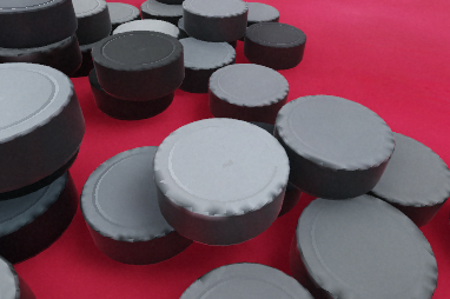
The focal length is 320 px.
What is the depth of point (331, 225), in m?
0.084
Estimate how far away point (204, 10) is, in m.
0.161
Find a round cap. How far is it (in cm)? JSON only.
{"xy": [14, 125], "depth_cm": 6.6}
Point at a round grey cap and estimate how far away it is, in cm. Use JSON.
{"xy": [232, 175], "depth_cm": 7.7}
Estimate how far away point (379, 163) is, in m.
0.084
